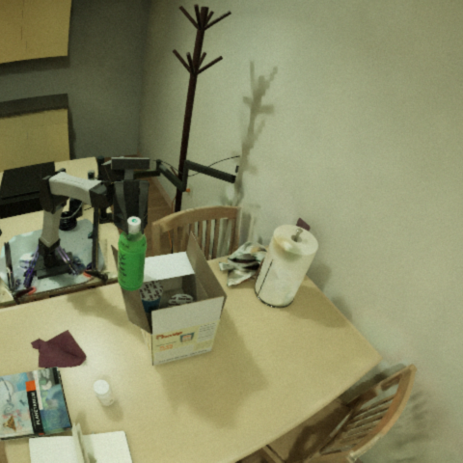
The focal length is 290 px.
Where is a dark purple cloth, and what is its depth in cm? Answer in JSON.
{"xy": [55, 349], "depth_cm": 77.6}
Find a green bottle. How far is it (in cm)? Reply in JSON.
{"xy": [131, 272], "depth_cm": 66.3}
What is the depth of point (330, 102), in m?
1.068
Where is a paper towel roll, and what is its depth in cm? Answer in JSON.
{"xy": [290, 252], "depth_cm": 95.1}
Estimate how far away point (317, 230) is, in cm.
127.5
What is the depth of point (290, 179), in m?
1.371
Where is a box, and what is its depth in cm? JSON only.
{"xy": [176, 340], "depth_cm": 78.4}
